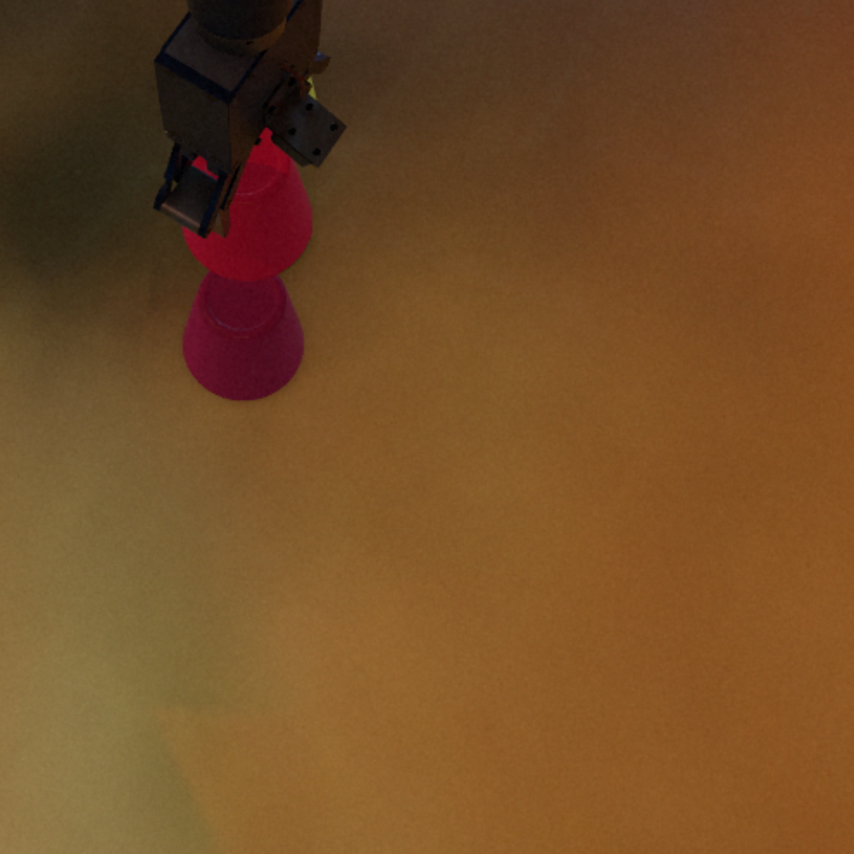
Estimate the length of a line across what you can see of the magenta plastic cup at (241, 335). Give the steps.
Physical size ≈ 7.5 cm
Edge pixels: (182, 333), (303, 339)
Size in the image = √((303 − 182)² + (339 − 333)²) = 121 px
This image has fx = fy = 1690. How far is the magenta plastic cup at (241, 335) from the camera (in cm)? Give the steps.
Depth = focal length × physical size / size in the image = 1690 × 7.5 / 121 = 104.8 cm
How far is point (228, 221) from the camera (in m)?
0.920
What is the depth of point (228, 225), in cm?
92.4
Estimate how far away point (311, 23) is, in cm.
80.8
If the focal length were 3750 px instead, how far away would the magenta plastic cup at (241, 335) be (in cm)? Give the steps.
Depth = focal length × physical size / size in the image = 3750 × 7.5 / 121 = 232.4 cm
